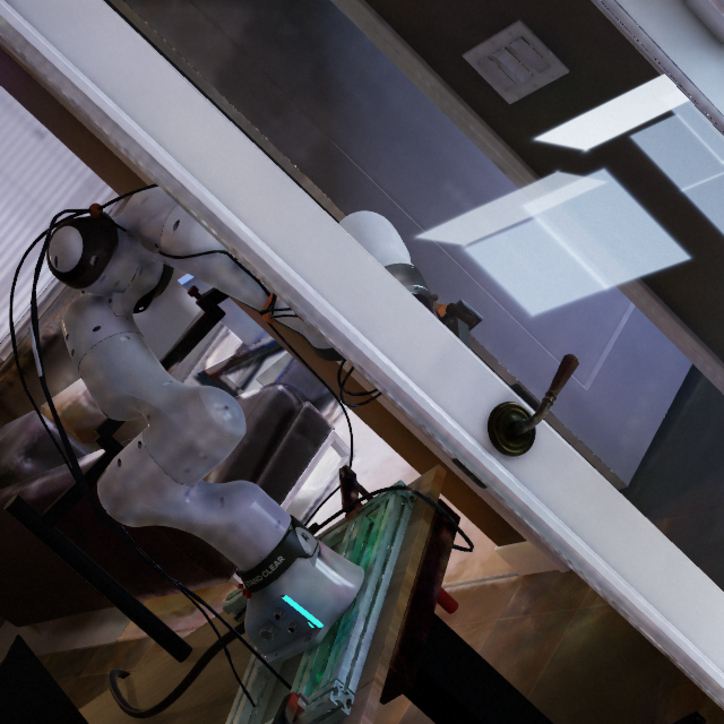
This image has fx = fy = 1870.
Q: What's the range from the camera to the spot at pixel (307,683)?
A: 2.64 meters
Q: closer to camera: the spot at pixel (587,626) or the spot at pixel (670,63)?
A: the spot at pixel (670,63)
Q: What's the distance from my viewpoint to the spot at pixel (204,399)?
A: 2.64 meters
